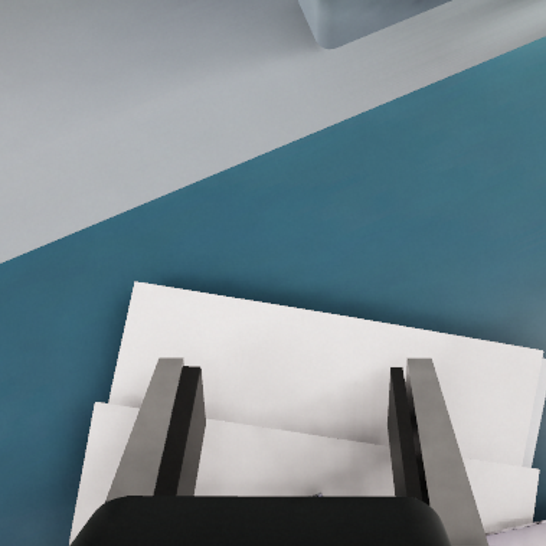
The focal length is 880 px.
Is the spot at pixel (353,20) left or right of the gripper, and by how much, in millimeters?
Right by 11 millimeters
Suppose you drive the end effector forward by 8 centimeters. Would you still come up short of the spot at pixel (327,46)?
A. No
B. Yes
A
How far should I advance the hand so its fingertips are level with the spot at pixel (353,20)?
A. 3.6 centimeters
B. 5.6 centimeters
B
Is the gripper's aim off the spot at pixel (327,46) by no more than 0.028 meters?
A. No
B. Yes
A
